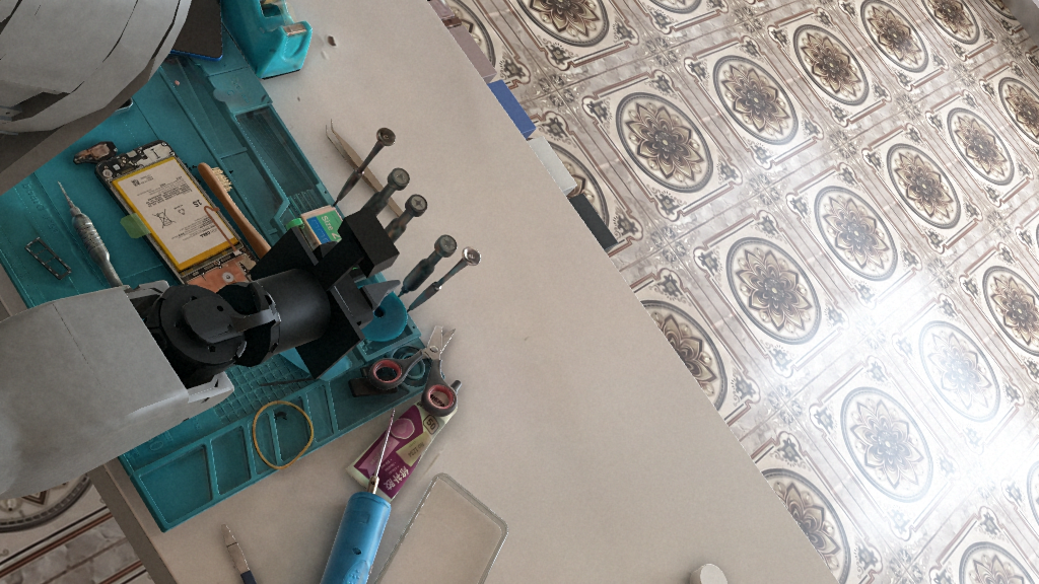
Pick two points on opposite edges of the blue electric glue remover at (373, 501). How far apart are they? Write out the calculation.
Physical size ≈ 3.1 cm
Endpoints: (352, 494), (390, 507)
Size in pixels = sqrt((390 - 352)^2 + (507 - 494)^2) = 40 px
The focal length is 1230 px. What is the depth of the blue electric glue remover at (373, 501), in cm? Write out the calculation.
Distance = focal length * physical size / size in pixels = 1230 * 3.1 / 40 = 95.3 cm
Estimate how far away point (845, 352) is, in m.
2.720
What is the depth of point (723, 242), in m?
2.678
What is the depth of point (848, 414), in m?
2.620
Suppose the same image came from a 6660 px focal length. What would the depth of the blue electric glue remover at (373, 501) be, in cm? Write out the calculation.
Distance = focal length * physical size / size in pixels = 6660 * 3.1 / 40 = 516.1 cm
